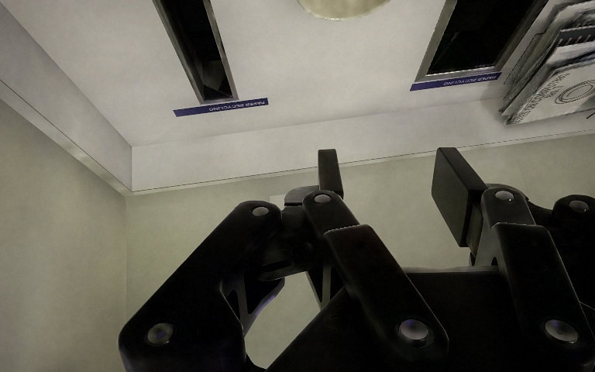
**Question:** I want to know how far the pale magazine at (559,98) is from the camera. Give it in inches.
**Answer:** 31.3 inches

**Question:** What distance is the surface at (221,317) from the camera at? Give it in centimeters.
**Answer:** 8.7 centimeters

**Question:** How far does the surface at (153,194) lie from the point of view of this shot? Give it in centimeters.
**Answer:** 88.8 centimeters

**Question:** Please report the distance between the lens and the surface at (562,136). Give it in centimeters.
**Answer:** 89.5 centimeters

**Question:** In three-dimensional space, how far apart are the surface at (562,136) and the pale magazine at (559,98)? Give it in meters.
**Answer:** 0.133 meters

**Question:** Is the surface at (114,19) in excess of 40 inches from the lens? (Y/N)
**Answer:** N

